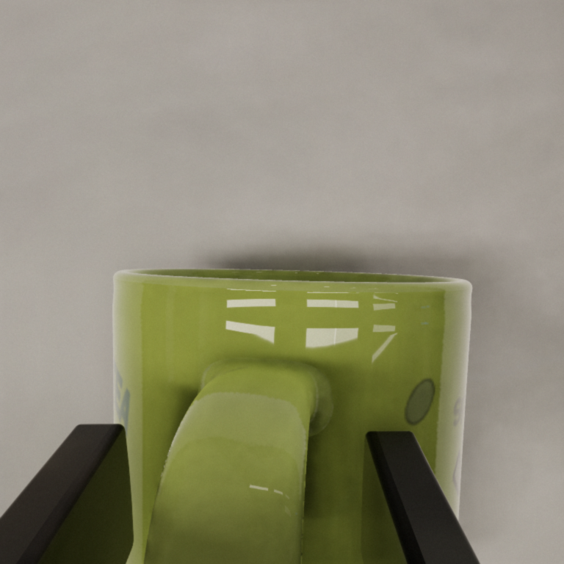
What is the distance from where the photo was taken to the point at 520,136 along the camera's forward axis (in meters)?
0.17

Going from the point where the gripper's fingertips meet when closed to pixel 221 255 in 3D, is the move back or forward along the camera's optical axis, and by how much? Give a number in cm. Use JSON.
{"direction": "forward", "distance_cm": 9.1}

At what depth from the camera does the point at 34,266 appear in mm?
167

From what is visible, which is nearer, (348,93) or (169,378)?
(169,378)

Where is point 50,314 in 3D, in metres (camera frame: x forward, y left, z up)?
(0.167, 0.080, -0.011)

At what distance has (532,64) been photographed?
0.16m

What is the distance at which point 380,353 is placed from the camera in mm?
83

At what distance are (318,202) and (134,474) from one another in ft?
0.34

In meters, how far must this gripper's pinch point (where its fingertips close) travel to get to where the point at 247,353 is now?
0.02

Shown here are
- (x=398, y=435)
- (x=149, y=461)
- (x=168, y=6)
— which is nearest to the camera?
(x=398, y=435)

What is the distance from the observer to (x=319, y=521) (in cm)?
8.3

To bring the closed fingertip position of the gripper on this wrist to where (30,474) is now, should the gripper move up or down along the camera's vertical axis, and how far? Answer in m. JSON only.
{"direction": "down", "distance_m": 0.037}

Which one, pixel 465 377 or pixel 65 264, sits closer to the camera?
pixel 465 377

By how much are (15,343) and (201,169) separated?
8.8 cm

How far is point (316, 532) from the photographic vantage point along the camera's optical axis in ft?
0.27

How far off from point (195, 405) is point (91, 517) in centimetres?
1.8

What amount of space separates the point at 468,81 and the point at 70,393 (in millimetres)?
173

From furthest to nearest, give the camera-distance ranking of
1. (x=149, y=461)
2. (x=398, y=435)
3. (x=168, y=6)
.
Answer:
(x=168, y=6), (x=149, y=461), (x=398, y=435)

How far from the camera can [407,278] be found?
0.14 m

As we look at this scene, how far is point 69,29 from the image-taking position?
0.16m

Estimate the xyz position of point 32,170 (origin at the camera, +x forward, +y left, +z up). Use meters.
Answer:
(0.166, 0.085, 0.038)

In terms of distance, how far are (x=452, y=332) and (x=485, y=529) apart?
11.3 cm

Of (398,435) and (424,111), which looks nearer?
(398,435)

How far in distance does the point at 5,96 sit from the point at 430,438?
16.9cm

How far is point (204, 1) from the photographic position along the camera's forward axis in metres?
0.16

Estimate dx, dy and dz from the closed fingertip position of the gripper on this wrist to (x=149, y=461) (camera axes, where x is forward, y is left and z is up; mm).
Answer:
(17, 19, -4)

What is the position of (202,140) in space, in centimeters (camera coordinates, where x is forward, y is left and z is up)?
(16.5, 2.7, 4.8)
